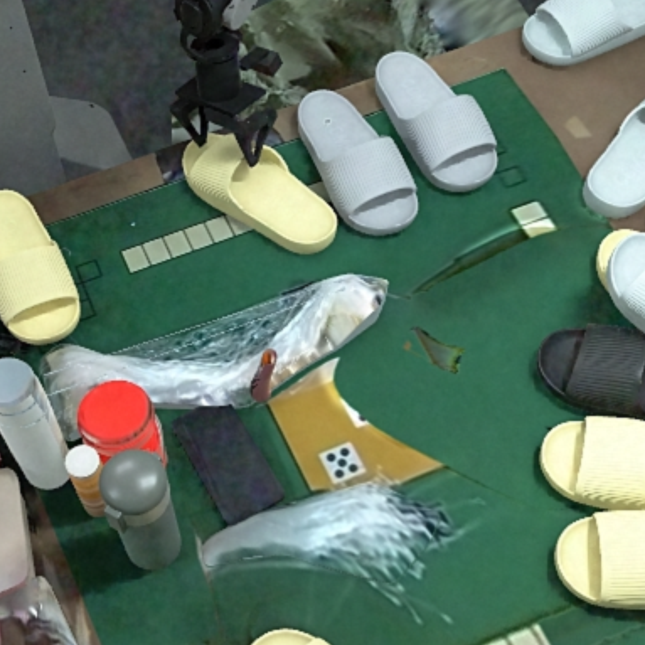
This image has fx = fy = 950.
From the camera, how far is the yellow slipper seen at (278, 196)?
1.32 meters.
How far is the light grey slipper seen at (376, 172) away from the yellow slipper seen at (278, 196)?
0.14 meters.
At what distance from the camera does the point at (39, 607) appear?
1.00 meters.
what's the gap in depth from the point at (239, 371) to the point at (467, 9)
0.60 meters.
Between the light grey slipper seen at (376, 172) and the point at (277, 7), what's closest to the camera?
The light grey slipper seen at (376, 172).
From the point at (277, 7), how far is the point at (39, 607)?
1.10 meters.
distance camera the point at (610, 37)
1.49 meters.
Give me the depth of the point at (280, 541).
1.09 meters.
